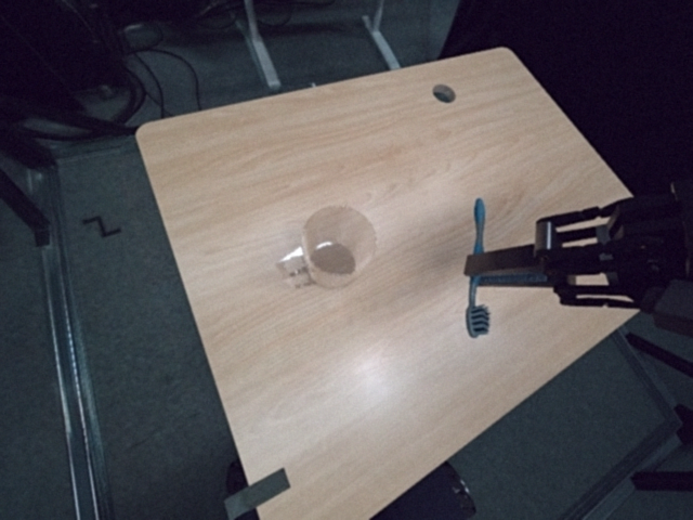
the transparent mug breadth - 6.9 cm
